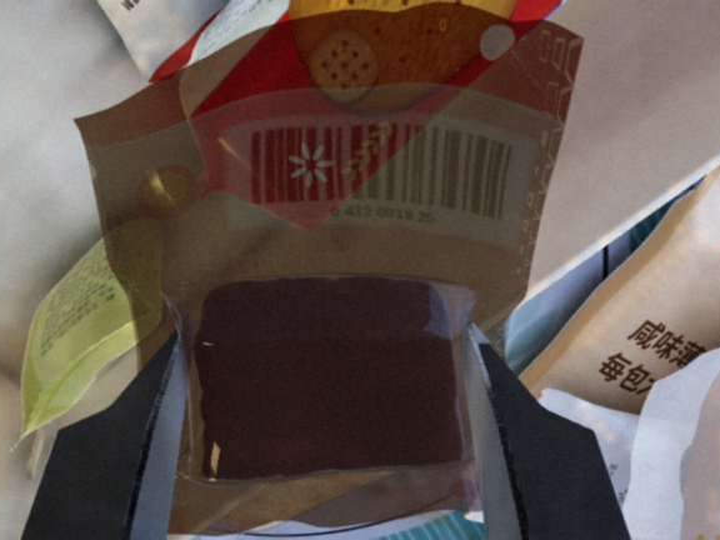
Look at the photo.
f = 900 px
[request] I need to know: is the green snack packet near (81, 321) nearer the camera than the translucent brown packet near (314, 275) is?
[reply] nope
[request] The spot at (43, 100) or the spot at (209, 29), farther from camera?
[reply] the spot at (43, 100)
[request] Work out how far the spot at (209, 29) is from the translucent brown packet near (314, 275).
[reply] 9.6 cm
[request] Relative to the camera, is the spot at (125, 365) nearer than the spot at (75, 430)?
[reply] nope
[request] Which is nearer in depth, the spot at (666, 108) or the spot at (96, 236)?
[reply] the spot at (666, 108)
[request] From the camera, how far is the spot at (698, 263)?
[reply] 25.3 cm
